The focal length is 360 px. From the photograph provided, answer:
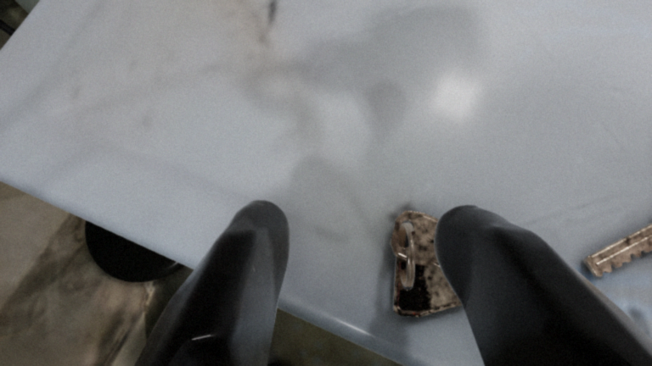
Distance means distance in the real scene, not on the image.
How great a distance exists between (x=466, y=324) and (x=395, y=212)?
4.9 centimetres

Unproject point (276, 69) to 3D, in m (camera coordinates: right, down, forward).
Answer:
(-0.023, -0.054, 0.172)

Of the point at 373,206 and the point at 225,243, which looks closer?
the point at 225,243

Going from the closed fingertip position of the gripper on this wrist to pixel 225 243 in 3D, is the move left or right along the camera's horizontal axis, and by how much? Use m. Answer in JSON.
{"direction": "left", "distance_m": 0.030}

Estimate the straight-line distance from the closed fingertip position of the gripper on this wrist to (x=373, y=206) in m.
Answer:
0.045

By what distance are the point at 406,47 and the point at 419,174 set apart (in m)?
0.064

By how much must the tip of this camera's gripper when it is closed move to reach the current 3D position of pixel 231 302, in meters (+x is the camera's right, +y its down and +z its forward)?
(-0.025, 0.008, -0.047)

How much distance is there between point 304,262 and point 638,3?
20.0 centimetres

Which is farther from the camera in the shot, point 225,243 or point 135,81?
point 135,81

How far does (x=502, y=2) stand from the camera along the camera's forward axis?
179 millimetres

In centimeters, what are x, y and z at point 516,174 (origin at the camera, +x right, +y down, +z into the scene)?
(7.9, -0.4, 15.1)

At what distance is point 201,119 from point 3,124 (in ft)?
0.301

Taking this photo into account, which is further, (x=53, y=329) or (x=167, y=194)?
(x=53, y=329)

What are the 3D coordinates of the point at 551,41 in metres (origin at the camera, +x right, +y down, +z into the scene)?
(0.106, -0.066, 0.171)

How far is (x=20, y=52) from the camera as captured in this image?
179mm

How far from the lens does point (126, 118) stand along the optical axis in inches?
6.54

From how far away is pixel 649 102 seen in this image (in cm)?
15.9

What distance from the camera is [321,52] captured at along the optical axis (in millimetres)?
174

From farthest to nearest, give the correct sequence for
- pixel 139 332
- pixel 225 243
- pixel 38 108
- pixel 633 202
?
pixel 139 332 > pixel 38 108 > pixel 633 202 > pixel 225 243

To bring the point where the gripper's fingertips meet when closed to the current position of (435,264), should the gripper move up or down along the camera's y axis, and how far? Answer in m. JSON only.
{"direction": "down", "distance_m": 0.020}

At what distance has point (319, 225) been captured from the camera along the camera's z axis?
0.148 m

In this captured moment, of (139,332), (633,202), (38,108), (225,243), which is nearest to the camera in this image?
(225,243)

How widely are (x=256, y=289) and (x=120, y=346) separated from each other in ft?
3.145

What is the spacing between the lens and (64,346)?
84.0 cm

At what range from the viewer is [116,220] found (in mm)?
152

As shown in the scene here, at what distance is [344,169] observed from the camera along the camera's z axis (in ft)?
0.508

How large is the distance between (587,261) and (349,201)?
92 millimetres
